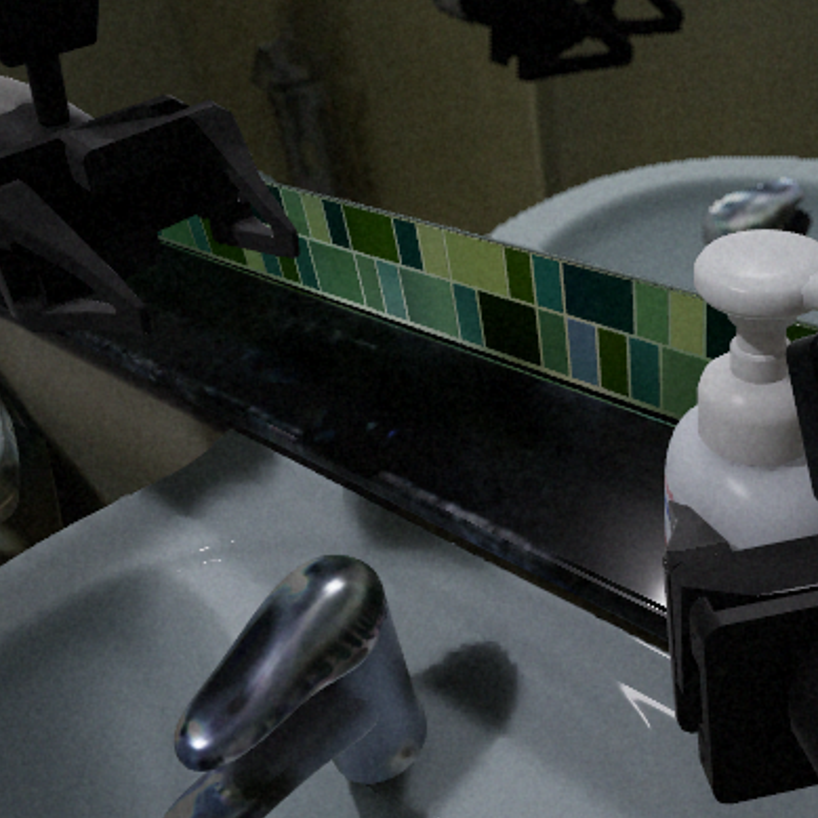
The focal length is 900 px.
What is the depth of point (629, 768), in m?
0.44
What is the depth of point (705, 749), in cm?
25.8
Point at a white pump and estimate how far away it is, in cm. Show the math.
Location: (739, 398)
Edge pixels: (780, 231), (787, 462)
Apparent size = sqrt((787 - 780)^2 + (462 - 231)^2) = 231 px
Actual size ≈ 7.7 cm
Distance from the camera = focal length * actual size / apparent size = 900 * 7.7 / 231 = 30.0 cm
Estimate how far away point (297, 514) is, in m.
0.59
